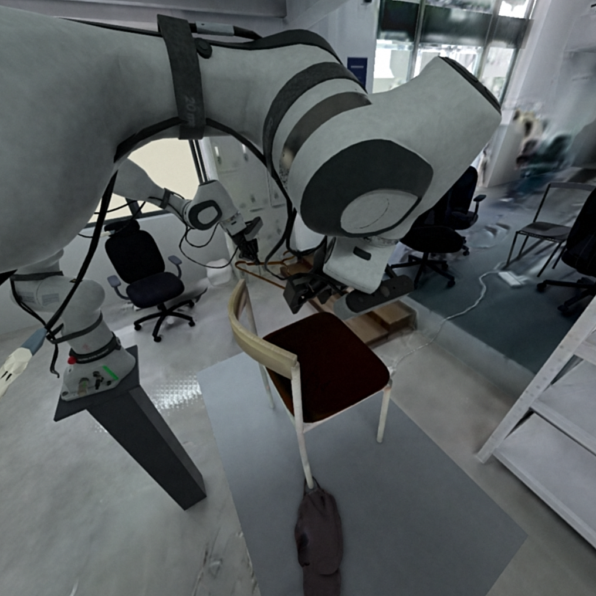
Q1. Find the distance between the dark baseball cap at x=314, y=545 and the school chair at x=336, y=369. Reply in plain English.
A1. Around 52.4 cm, point to point.

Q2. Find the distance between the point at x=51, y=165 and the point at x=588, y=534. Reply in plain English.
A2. Around 211.7 cm, point to point.

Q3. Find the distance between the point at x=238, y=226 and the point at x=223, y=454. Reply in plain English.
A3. Around 89.5 cm, point to point.

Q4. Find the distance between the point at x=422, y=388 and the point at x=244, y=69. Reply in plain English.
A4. Around 229.1 cm, point to point.

